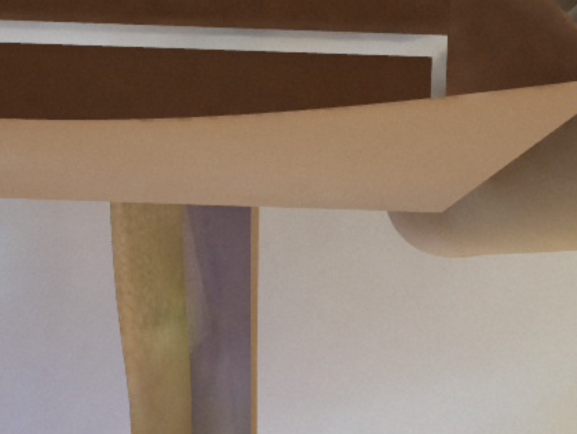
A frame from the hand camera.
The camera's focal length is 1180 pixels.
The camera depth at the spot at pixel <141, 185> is 35.6 centimeters.
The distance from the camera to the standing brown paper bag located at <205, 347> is 57.6 centimeters.
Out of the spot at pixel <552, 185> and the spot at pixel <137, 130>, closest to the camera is the spot at pixel <137, 130>.
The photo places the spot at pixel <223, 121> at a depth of 20.5 centimeters.
